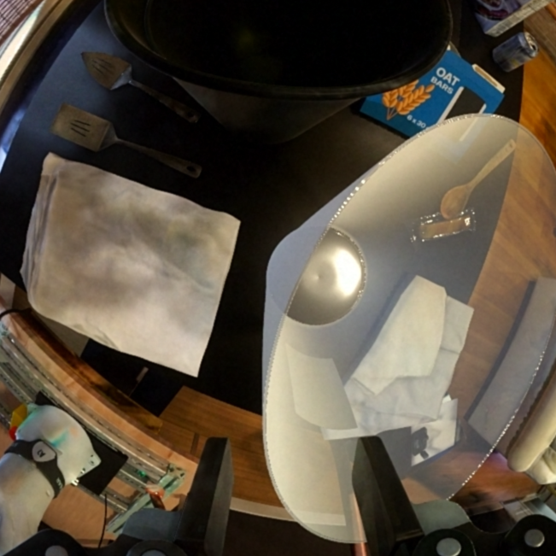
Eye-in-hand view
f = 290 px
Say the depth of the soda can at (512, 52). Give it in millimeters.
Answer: about 327 millimeters
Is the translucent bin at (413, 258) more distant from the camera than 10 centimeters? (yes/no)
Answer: yes
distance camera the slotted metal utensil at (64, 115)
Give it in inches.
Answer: about 12 inches
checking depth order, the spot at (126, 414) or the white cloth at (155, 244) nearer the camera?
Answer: the white cloth at (155, 244)
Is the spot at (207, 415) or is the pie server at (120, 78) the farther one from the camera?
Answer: the spot at (207, 415)
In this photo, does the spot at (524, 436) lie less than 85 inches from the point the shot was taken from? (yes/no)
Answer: yes
